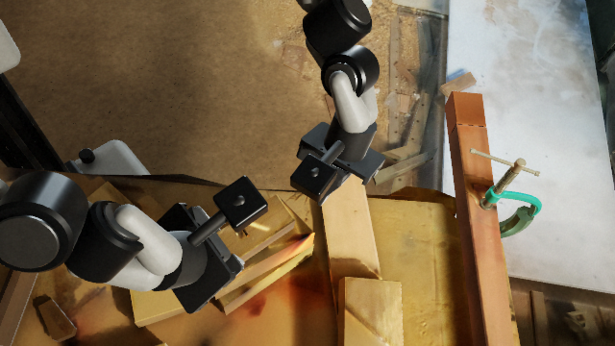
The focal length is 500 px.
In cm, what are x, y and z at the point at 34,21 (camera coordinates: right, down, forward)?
(-110.2, -61.0, 200.7)

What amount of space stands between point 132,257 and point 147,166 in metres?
1.333

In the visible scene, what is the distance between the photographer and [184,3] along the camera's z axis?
2.118 meters

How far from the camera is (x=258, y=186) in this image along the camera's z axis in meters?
1.689

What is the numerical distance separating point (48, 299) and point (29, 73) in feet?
4.826

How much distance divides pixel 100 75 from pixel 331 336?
5.148 ft

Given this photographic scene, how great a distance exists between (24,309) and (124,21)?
1.629 m

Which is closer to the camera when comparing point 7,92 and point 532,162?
point 7,92

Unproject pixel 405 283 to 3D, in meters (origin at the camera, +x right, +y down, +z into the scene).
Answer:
(0.145, 0.163, 0.738)

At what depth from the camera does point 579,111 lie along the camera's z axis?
1.751 metres

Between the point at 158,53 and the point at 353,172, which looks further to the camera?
the point at 158,53

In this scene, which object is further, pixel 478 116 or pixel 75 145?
pixel 75 145

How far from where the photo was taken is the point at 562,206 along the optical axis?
5.154 feet

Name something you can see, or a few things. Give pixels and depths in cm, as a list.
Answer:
- long reddish brown wooden plank (487, 332): 66.4 cm
- wooden block (237, 299): 67.4 cm
- offcut (61, 321): 66.6 cm
- small wood scrap (469, 80): 178.2 cm

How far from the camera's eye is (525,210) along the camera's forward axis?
773 mm

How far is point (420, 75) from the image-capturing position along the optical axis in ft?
6.553

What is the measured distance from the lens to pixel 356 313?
0.650 meters

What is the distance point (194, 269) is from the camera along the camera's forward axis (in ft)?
1.621
